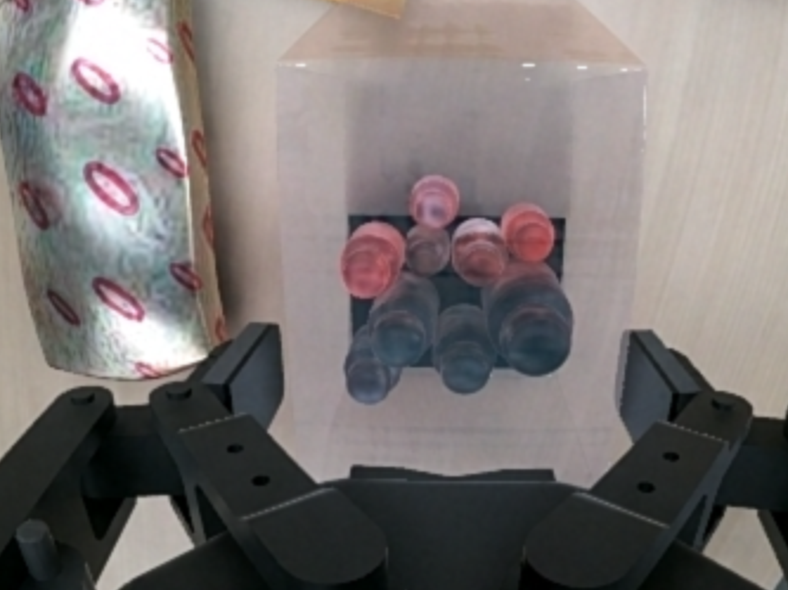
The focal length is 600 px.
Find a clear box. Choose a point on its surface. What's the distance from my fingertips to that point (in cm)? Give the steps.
Where the fingertips would meet: at (450, 355), depth ≈ 15.3 cm
Clear box: at (446, 202), depth ≈ 12.8 cm
Forward = object depth - fingertip depth = 12.8 - 15.3 = -2.5 cm
Right of the fingertips ≈ -0.2 cm
Down from the fingertips ≈ -3.8 cm
Distance = sqrt(forward^2 + right^2 + down^2) = sqrt((-2.5)^2 + (-0.2)^2 + (-3.8)^2) = 4.6 cm
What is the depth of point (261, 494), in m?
0.069
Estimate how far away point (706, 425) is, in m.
0.093
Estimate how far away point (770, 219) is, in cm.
20.7
